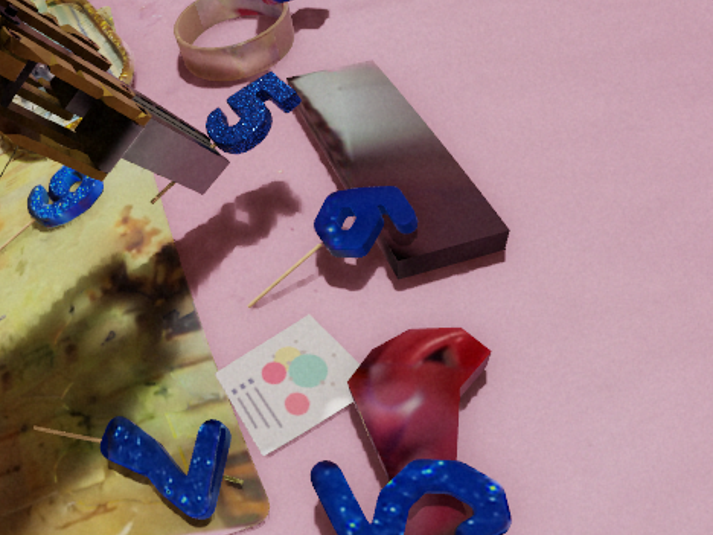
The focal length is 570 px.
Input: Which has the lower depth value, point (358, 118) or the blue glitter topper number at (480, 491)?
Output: The blue glitter topper number at (480, 491).
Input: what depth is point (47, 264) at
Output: ~30.7 centimetres.
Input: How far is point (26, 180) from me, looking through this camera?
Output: ~34.6 centimetres.
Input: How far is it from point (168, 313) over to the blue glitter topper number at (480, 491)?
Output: ~17.8 centimetres.
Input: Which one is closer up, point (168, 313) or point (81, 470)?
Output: Point (81, 470).
